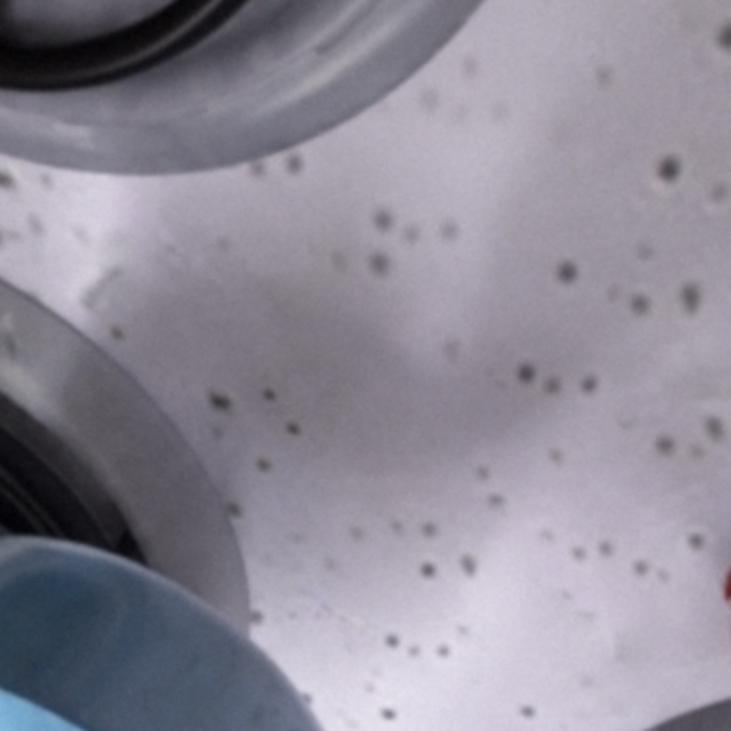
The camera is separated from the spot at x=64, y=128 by 151 mm.
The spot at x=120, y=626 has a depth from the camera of 101 mm.
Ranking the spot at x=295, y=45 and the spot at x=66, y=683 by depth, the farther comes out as the spot at x=295, y=45.
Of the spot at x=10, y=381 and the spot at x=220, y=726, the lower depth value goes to the spot at x=220, y=726.
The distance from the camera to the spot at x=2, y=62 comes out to 139 mm.
